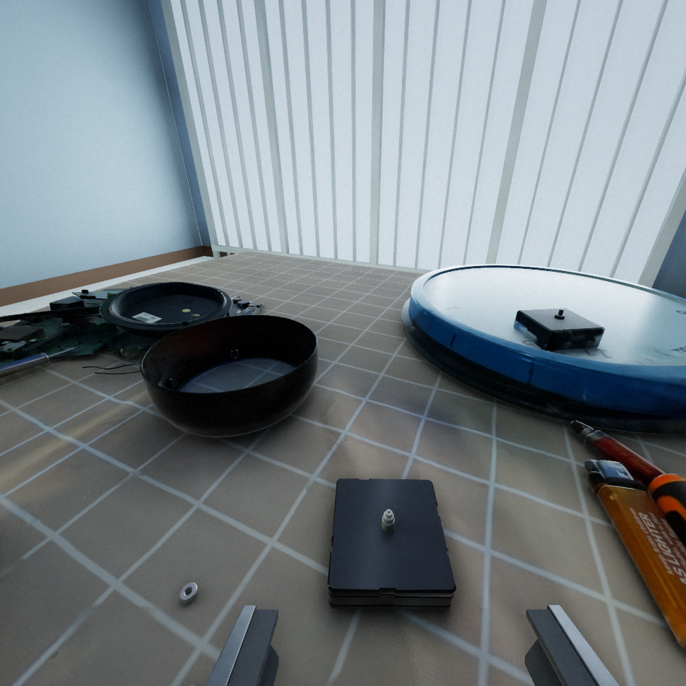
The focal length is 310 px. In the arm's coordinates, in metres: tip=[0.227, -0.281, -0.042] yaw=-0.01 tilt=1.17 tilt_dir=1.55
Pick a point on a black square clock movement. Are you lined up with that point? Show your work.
Black square clock movement: at (376, 555)
Spot straight below the gripper: (393, 626)
Offset right in the picture ≈ -0.006 m
Offset up in the picture ≈ 0.020 m
Picture right, in the arm's axes = (cos(yaw), sin(yaw)) = (cos(-0.01), sin(-0.01)) = (1.000, -0.010)
Picture up, in the arm's axes = (-sin(yaw), cos(yaw)) = (0.010, 1.000)
Move = offset right × picture right + offset up × picture up = -0.006 × (1.000, -0.010) + 0.020 × (0.010, 1.000) = (-0.006, 0.020) m
New position = tip + move = (0.227, -0.281) + (-0.006, 0.020) = (0.221, -0.261) m
Distance to move = √((-0.006)² + 0.020²) = 0.021 m
Lined up (within 0.02 m)? 0.021 ≥ 0.02, so no
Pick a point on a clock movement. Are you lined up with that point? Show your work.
Clock movement: at (558, 329)
Spot straight below the gripper: (393, 626)
Offset right in the picture ≈ 0.150 m
Offset up in the picture ≈ 0.168 m
Picture right, in the arm's axes = (cos(yaw), sin(yaw)) = (cos(-0.01), sin(-0.01)) = (1.000, -0.010)
Picture up, in the arm's axes = (-sin(yaw), cos(yaw)) = (0.010, 1.000)
Move = offset right × picture right + offset up × picture up = 0.150 × (1.000, -0.010) + 0.168 × (0.010, 1.000) = (0.152, 0.167) m
New position = tip + move = (0.227, -0.281) + (0.152, 0.167) = (0.379, -0.114) m
Distance to move = √(0.152² + 0.167²) = 0.226 m
Lined up (within 0.02 m)? 0.226 ≥ 0.02, so no
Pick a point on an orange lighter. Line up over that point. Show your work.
Orange lighter: at (681, 581)
Spot straight below the gripper: (393, 626)
Offset right in the picture ≈ 0.130 m
Offset up in the picture ≈ 0.011 m
Picture right, in the arm's axes = (cos(yaw), sin(yaw)) = (cos(-0.01), sin(-0.01)) = (1.000, -0.010)
Picture up, in the arm's axes = (-sin(yaw), cos(yaw)) = (0.010, 1.000)
Move = offset right × picture right + offset up × picture up = 0.130 × (1.000, -0.010) + 0.011 × (0.010, 1.000) = (0.130, 0.010) m
New position = tip + move = (0.227, -0.281) + (0.130, 0.010) = (0.357, -0.271) m
Distance to move = √(0.130² + 0.010²) = 0.130 m
Lined up before the move (within 0.02 m)? 0.130 ≥ 0.02, so no
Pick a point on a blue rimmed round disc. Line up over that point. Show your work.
Blue rimmed round disc: at (665, 335)
Spot straight below the gripper: (393, 626)
Offset right in the picture ≈ 0.278 m
Offset up in the picture ≈ 0.201 m
Picture right, in the arm's axes = (cos(yaw), sin(yaw)) = (cos(-0.01), sin(-0.01)) = (1.000, -0.010)
Picture up, in the arm's axes = (-sin(yaw), cos(yaw)) = (0.010, 1.000)
Move = offset right × picture right + offset up × picture up = 0.278 × (1.000, -0.010) + 0.201 × (0.010, 1.000) = (0.280, 0.198) m
New position = tip + move = (0.227, -0.281) + (0.280, 0.198) = (0.507, -0.083) m
Distance to move = √(0.280² + 0.198²) = 0.343 m
Lined up before the move (within 0.02 m)? 0.343 ≥ 0.02, so no
